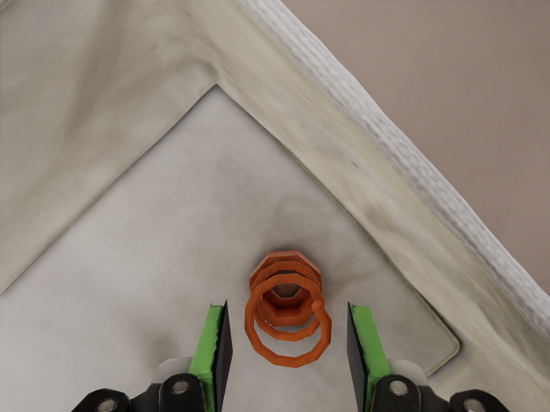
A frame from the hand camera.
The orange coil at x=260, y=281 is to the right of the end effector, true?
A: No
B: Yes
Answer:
A
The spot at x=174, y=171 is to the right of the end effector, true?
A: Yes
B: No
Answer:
B
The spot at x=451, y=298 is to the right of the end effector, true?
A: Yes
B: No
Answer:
A
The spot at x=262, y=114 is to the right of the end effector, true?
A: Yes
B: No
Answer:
B
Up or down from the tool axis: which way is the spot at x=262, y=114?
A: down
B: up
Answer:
B
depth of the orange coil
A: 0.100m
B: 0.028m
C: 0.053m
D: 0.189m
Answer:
D
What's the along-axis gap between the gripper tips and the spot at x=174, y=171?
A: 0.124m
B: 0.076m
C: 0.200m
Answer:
B
